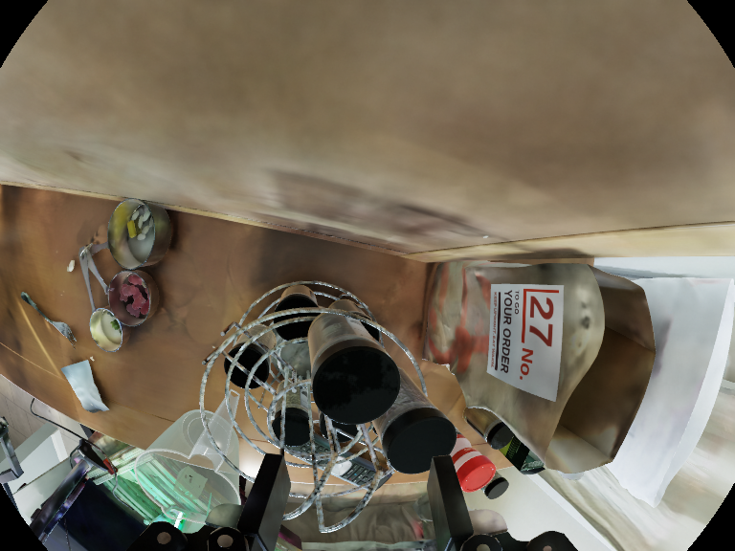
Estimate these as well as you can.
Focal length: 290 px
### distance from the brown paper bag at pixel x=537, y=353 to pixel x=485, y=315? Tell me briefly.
Estimated: 10.2 centimeters.

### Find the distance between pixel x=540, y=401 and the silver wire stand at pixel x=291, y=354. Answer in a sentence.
That's roughly 28.8 centimeters.

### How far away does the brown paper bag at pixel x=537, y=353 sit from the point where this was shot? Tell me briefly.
Roughly 15.5 centimeters from the viewpoint.

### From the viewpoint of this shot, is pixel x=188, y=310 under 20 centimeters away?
No

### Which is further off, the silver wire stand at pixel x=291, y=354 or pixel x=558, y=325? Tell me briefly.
Farther: the silver wire stand at pixel x=291, y=354

